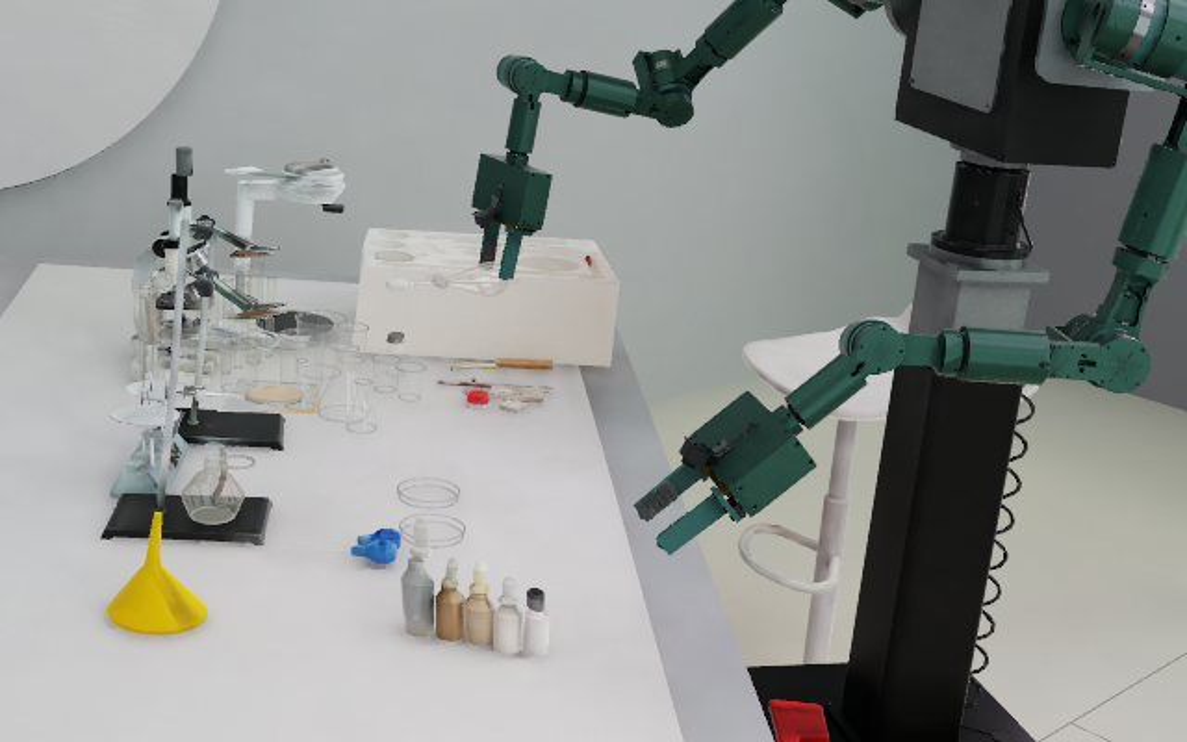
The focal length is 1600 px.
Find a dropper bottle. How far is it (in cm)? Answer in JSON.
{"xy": [412, 579], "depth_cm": 177.1}
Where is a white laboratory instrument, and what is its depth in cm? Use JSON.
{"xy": [299, 179], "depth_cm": 269.8}
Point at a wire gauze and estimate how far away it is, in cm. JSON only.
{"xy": [297, 396], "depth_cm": 203.9}
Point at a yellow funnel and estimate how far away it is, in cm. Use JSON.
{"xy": [153, 600], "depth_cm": 174.9}
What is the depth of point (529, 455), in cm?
238.2
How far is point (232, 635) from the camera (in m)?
1.76
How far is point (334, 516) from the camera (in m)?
2.10
